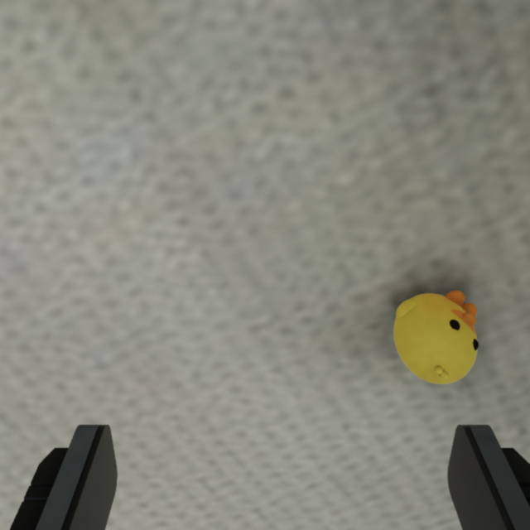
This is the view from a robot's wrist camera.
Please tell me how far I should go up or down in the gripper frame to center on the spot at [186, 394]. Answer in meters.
0.066 meters down
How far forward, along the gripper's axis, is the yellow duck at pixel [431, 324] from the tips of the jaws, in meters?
0.065 meters
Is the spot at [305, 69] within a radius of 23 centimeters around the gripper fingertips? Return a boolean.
true
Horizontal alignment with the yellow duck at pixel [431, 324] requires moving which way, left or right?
right
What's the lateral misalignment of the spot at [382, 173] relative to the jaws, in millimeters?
39 millimeters right
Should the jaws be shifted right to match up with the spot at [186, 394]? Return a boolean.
false
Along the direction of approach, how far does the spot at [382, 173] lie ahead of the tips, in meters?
0.094 meters
